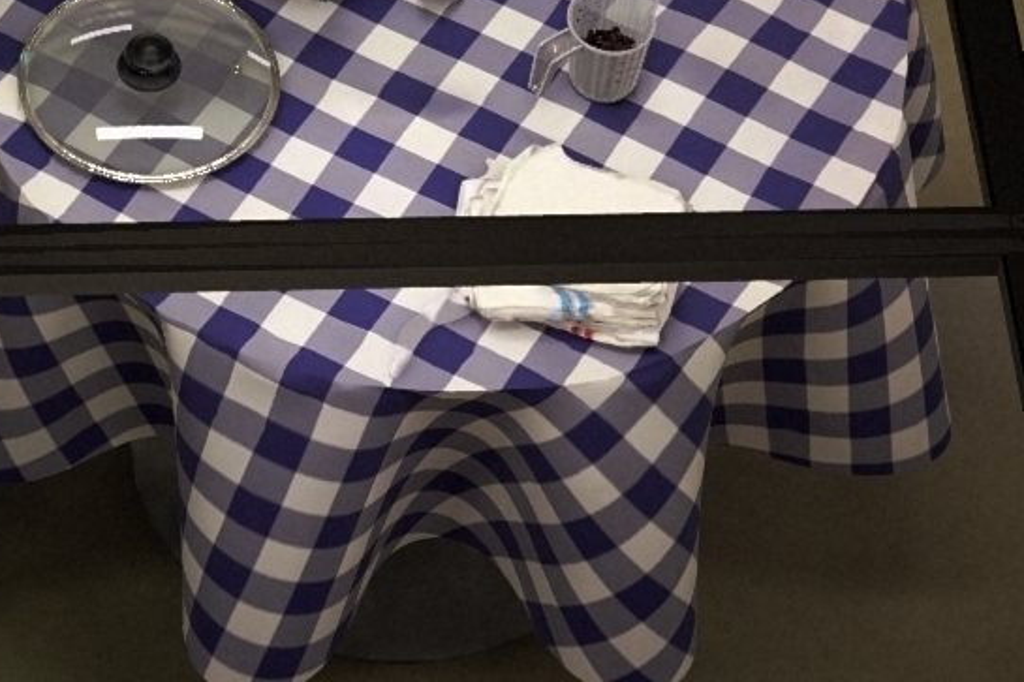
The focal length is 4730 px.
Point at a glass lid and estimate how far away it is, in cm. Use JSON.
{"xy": [155, 81], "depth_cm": 437.0}
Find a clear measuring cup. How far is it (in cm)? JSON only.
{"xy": [637, 19], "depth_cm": 442.5}
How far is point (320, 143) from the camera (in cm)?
438.3
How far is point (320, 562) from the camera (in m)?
4.334
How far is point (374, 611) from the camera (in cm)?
491.9
